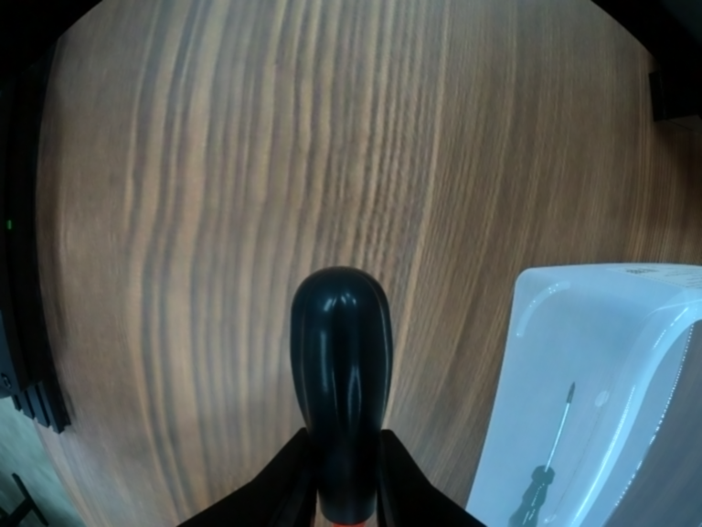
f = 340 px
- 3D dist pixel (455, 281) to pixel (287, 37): 13.6 cm.
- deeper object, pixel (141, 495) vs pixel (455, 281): Pixel (141, 495).
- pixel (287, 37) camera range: 13.1 cm.
